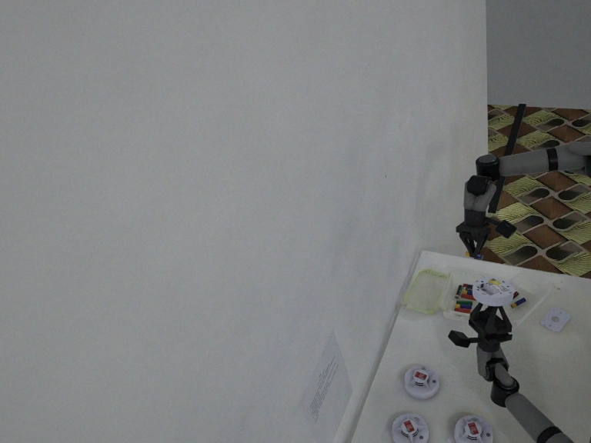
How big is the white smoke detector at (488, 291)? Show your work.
True span ≈ 9.6 cm
Edges: (472, 291), (513, 291)
Span in pixels = 513 − 472 = 41 px
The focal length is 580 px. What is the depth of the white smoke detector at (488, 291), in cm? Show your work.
Depth = focal length × true span / span in pixels = 580 × 9.6 / 41 = 135.8 cm
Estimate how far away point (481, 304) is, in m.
1.48
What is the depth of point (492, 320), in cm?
142.8
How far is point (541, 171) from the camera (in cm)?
154.2
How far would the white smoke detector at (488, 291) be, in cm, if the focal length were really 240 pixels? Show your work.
Depth = focal length × true span / span in pixels = 240 × 9.6 / 41 = 56.2 cm
